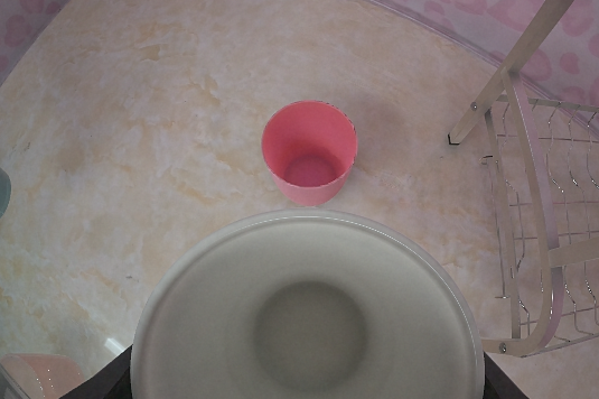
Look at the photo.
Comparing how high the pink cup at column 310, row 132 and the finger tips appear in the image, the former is higher.
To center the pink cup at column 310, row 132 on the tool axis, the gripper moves 0.009 m to the left and 0.029 m down.
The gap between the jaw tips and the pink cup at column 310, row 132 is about 0.275 m.
